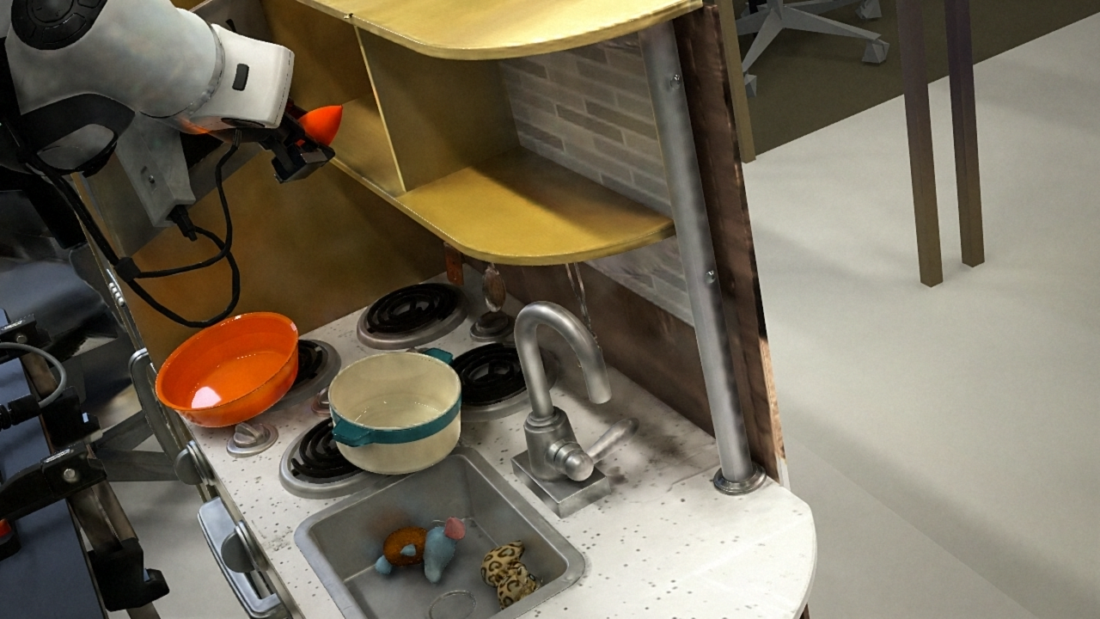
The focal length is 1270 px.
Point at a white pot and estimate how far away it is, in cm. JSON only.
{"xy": [422, 402], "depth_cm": 126.1}
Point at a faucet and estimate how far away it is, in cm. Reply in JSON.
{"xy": [538, 457], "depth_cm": 109.5}
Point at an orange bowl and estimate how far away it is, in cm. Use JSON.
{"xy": [244, 380], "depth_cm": 137.7}
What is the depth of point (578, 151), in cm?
107.7
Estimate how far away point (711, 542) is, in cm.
101.8
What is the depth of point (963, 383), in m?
2.08
